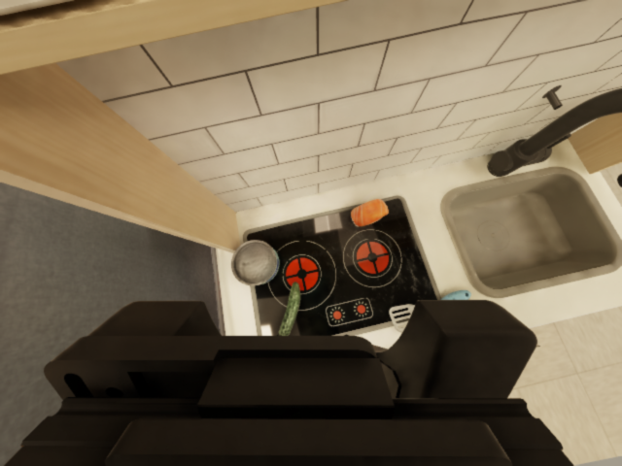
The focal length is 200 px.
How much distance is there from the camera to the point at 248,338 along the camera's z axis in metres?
0.039

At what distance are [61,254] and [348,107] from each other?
38.6cm

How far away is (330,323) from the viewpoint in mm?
301

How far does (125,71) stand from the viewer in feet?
0.397

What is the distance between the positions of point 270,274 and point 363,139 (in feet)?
0.699

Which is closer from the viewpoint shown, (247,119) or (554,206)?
(247,119)

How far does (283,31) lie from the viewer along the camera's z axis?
0.393 feet

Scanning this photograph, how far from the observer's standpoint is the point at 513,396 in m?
0.846

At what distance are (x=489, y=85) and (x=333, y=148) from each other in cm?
15.9

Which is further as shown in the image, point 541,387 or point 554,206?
point 541,387

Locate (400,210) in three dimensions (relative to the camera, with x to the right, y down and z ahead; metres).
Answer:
(0.149, -0.038, 0.337)

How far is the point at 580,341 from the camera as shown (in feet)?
2.895

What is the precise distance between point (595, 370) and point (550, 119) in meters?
1.264

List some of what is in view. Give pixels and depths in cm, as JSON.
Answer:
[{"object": "spatula", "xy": [410, 310], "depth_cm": 29.0}, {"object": "green cucumber", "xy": [295, 306], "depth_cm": 29.2}]

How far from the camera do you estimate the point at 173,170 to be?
0.196m

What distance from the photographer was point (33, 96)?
98mm

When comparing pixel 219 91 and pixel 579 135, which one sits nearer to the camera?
pixel 219 91

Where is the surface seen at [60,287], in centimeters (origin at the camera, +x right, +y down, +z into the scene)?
(-30.8, 6.8, 25.0)
